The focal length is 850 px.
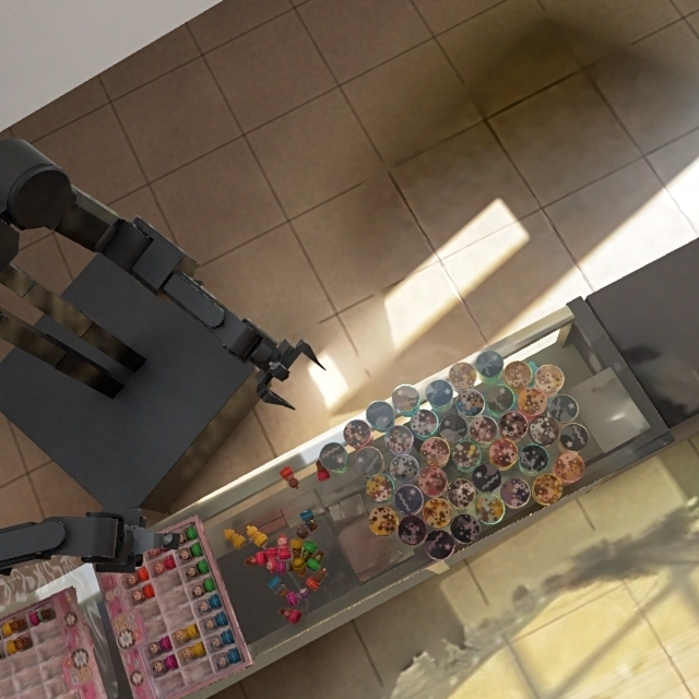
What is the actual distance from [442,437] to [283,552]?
0.344 meters

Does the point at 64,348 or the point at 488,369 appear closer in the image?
the point at 488,369

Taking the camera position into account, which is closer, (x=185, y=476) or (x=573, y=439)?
(x=573, y=439)

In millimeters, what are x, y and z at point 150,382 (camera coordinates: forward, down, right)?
(2371, 92, -553)

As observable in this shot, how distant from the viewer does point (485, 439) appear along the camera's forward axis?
4.773 feet

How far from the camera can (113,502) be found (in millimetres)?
2294

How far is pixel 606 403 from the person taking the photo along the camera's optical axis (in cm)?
150.7

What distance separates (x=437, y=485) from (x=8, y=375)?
1504mm

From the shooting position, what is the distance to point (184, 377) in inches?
93.01

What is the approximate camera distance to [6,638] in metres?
1.520

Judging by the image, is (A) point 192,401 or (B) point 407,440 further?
(A) point 192,401

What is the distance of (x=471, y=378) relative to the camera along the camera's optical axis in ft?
4.877

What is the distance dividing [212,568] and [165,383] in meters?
0.950

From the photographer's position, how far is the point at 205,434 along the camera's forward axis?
92.44 inches

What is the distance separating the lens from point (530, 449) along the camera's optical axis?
1.441 m

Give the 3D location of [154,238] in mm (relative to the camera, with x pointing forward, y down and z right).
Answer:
(1744, -226, -398)

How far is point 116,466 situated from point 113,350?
0.337 meters
